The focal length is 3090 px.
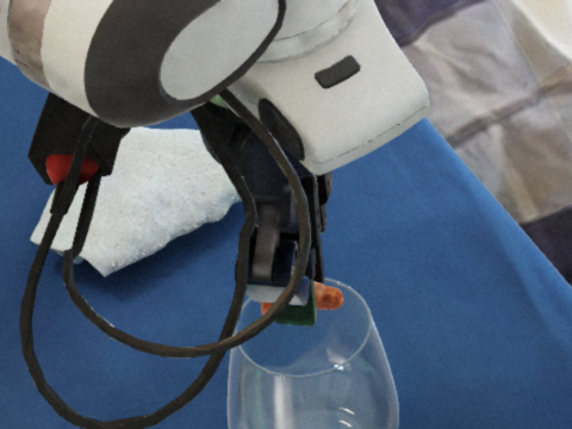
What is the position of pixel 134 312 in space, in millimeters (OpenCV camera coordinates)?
(-85, 55, 1737)

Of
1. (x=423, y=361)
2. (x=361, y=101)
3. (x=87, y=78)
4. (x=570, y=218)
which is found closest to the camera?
(x=87, y=78)

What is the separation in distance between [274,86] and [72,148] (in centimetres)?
9.9

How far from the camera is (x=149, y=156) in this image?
1.749m

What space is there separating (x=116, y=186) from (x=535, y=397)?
0.881ft

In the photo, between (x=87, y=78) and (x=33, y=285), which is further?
(x=33, y=285)

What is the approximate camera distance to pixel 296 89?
1372 mm

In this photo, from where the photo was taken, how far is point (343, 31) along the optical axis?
1388 mm

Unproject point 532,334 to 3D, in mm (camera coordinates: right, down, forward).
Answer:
(135, 66, 1700)

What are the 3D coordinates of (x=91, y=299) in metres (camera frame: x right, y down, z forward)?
(-0.110, 0.048, 1.746)

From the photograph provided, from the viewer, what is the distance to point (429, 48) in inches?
82.88

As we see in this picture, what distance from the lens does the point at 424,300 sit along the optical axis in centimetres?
172.2

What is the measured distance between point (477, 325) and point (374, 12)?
0.353 m

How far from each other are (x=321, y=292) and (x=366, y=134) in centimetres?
20.5

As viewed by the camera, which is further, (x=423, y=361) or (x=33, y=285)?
(x=423, y=361)

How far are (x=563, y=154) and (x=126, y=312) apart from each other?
0.466m

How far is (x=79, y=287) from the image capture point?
5.751 feet

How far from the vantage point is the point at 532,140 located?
6.859 ft

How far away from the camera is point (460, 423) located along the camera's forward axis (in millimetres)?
1663

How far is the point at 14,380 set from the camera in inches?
67.45

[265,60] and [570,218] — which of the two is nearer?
[265,60]

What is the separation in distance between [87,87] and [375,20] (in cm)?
16.9

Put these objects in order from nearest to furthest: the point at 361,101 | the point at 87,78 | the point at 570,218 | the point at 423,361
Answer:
the point at 87,78 < the point at 361,101 < the point at 423,361 < the point at 570,218
